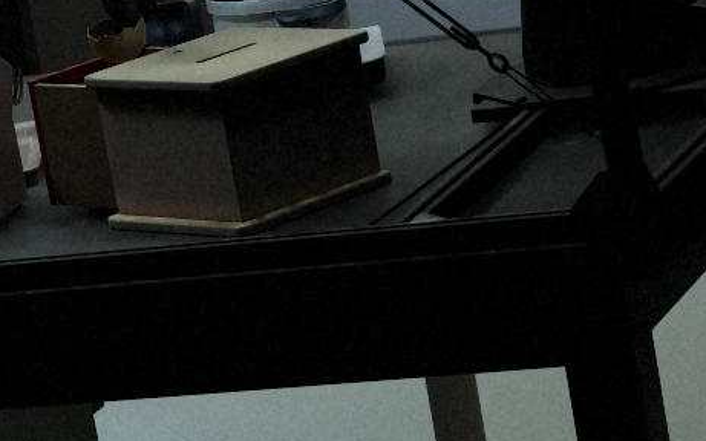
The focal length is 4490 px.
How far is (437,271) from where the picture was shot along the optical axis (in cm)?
298.3

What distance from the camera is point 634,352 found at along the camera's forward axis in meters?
2.972

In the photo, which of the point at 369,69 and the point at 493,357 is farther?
the point at 369,69

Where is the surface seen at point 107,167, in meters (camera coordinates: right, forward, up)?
(-0.177, 3.245, 0.038)

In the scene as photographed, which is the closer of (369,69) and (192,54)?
(192,54)

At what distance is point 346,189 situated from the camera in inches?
125.61

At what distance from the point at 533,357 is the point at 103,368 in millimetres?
313

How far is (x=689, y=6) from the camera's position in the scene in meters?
3.350

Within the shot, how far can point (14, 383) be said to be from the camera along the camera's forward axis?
3140 millimetres

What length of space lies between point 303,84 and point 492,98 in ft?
0.739

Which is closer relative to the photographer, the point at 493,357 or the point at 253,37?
the point at 493,357

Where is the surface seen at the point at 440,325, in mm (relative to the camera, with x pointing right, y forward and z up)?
(59, 3024, -71)

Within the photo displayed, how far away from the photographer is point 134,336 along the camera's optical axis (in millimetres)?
3100

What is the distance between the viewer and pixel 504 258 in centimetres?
296.5

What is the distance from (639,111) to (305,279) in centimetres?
41.4

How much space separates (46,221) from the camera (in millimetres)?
3303

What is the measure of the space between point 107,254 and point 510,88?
1.410ft
